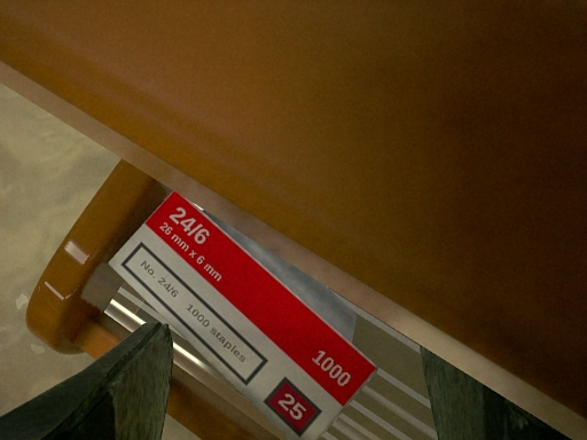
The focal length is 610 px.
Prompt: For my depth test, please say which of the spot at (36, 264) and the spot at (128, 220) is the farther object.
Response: the spot at (36, 264)

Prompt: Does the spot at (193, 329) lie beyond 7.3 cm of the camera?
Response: yep

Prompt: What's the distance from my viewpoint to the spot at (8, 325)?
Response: around 19.9 cm

